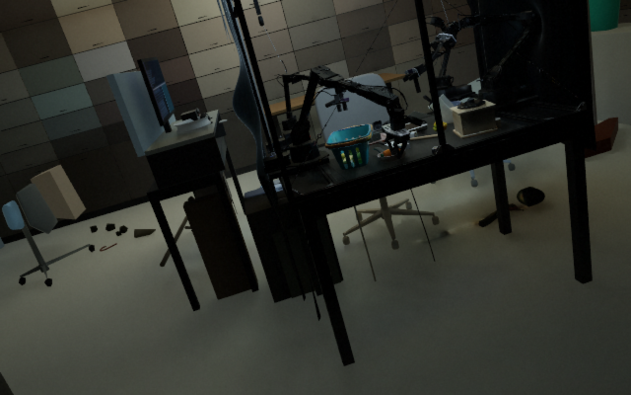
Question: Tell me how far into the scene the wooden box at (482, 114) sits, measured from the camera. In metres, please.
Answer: 1.85

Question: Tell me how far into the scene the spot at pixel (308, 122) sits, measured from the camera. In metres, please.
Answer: 2.02

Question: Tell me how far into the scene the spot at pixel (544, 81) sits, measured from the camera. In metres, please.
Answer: 1.99

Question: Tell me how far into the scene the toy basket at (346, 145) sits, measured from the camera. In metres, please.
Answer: 1.79

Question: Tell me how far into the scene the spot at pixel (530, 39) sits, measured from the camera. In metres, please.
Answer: 2.13

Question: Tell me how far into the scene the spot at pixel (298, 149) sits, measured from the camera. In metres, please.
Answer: 2.00

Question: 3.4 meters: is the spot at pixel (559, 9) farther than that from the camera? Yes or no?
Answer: No.

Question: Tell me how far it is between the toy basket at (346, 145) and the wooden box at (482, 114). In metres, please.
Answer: 0.58

